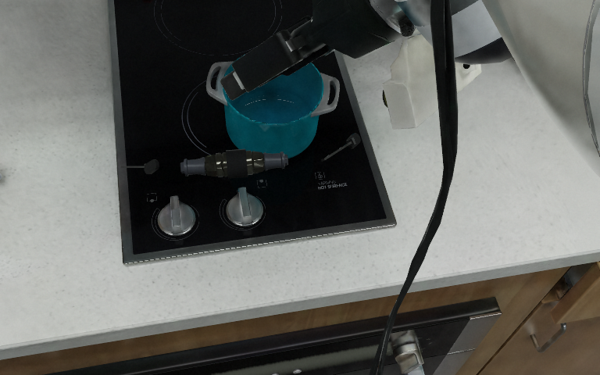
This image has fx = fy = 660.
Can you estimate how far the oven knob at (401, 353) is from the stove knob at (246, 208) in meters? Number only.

0.306

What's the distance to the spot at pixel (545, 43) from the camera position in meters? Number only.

0.167

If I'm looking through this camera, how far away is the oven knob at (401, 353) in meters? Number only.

0.861

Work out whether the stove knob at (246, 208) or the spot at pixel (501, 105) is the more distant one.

spot at pixel (501, 105)

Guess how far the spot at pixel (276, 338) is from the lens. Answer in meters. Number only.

0.808

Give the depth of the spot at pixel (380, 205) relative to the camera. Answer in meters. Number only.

0.754

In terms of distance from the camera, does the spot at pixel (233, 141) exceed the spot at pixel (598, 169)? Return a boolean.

true

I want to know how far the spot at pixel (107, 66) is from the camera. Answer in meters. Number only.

0.852

